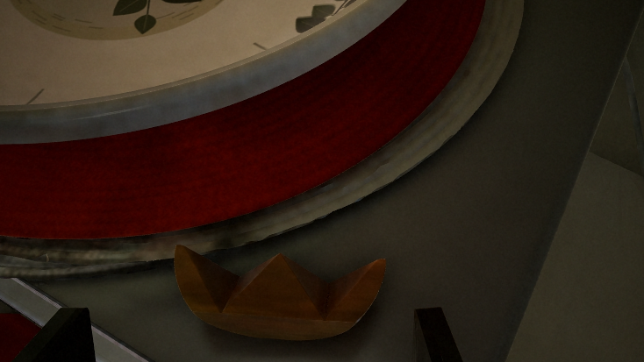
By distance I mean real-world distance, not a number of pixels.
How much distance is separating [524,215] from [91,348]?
17.0 centimetres

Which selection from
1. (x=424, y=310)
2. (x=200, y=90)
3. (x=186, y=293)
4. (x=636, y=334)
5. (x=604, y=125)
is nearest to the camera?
(x=424, y=310)

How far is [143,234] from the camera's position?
21.7cm

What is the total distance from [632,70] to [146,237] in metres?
0.48

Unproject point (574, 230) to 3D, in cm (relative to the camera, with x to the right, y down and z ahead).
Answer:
(25.3, 4.9, 57.5)

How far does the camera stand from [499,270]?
0.22 metres

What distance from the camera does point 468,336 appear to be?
209mm

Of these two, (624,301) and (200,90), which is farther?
(624,301)

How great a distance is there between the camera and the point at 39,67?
25.0cm

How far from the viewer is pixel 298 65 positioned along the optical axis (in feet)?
0.60

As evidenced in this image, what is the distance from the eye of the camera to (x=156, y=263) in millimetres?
222

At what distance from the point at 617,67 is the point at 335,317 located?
0.645ft

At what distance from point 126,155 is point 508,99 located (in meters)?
0.17

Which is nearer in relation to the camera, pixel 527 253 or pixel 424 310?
pixel 424 310

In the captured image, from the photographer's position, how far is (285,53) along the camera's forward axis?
0.582 feet

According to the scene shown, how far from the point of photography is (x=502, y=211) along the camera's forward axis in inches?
9.33

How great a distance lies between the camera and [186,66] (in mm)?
249

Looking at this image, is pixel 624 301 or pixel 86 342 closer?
pixel 86 342

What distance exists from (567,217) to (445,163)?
0.39 metres

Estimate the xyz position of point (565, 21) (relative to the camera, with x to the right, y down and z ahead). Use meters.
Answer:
(0.126, -0.083, 0.298)

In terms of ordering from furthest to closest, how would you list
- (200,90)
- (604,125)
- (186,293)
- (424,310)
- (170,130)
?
(604,125), (170,130), (186,293), (200,90), (424,310)

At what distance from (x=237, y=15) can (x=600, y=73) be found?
0.18 meters

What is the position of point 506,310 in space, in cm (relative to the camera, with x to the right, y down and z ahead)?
(6.9, 4.9, 21.4)
